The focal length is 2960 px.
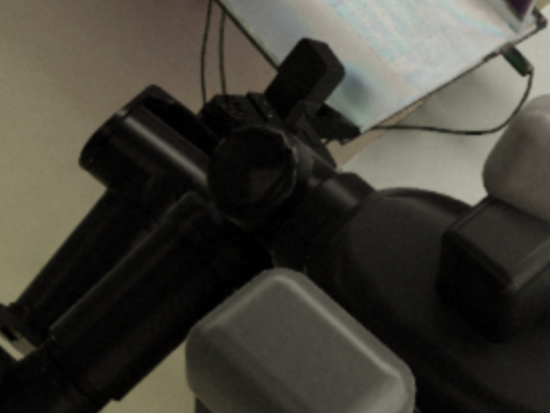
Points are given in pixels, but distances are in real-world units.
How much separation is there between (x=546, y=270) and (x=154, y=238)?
366 millimetres

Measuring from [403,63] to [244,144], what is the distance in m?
0.703

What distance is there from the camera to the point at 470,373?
2273 mm

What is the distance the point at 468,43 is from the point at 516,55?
5.2 cm

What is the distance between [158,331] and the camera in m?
2.434

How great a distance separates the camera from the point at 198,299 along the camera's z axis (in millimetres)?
2432

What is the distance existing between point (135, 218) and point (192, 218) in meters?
0.150

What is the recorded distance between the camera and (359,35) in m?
3.104

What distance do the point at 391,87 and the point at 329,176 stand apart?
66.1 cm

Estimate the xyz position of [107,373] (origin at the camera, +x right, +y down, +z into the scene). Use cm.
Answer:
(-13.7, 13.7, 243.7)

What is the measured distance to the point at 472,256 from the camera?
2241mm

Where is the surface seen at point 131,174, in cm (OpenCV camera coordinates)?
(-12.4, -2.8, 258.1)

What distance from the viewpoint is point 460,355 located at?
228.3cm

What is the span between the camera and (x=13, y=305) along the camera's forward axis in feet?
8.389

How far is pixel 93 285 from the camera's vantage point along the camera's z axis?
8.370 ft

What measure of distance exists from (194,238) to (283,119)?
0.982 ft

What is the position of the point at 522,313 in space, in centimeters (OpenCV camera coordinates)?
(19.0, 8.2, 226.7)

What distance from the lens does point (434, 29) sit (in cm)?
311.1
